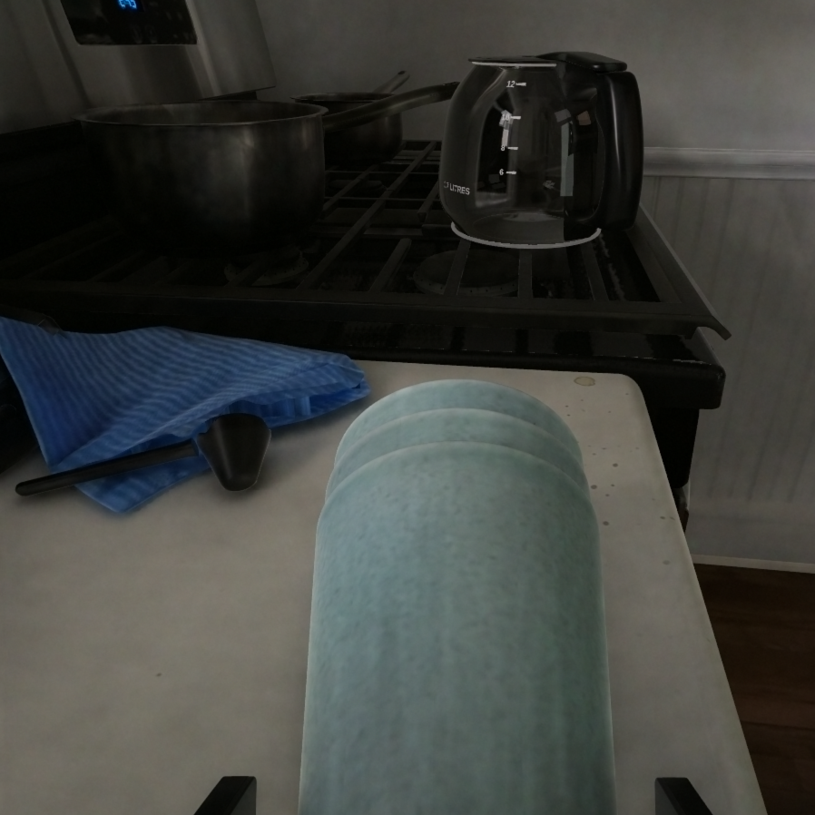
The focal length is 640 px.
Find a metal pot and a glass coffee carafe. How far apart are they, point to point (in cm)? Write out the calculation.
Metal pot: pixel (192, 211), depth: about 46.5 cm
Glass coffee carafe: pixel (516, 170), depth: about 48.0 cm
Difference across the image: about 24.0 cm
Depth difference = 48.0 - 46.5 = 1.5 cm
Straight-line distance = sqrt(difference across the image^2 + depth difference^2) = sqrt(24.0^2 + 1.5^2) = 24.0 cm
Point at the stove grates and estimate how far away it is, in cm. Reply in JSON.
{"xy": [24, 273], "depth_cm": 49.5}
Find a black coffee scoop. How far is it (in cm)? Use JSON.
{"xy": [240, 453], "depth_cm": 28.8}
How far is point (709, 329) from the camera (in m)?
1.28
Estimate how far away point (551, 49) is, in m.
1.08
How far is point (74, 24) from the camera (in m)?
0.60
